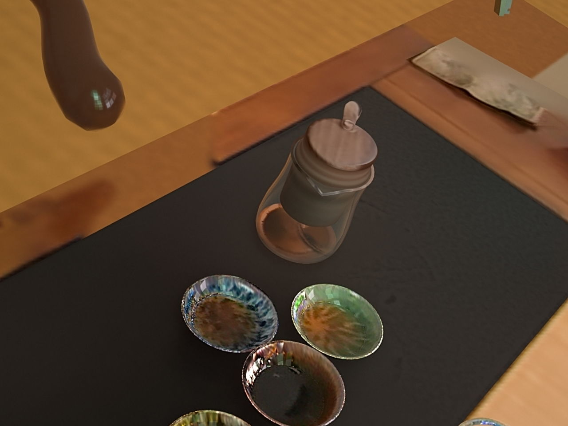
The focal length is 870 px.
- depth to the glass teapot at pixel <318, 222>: 80 cm
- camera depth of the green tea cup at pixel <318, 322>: 78 cm
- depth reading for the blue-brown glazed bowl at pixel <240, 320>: 75 cm
